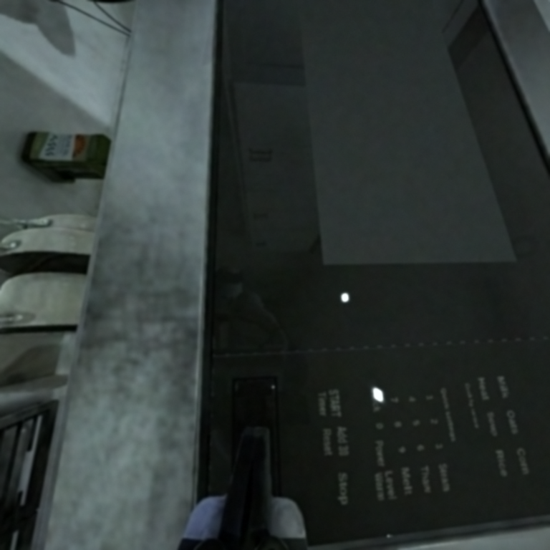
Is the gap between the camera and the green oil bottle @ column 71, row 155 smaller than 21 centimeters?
no

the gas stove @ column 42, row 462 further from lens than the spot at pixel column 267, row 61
yes

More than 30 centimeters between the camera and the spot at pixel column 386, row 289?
no

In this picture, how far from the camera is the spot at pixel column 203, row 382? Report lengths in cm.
13.7 centimeters

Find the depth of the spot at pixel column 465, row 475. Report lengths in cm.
12.8 centimeters

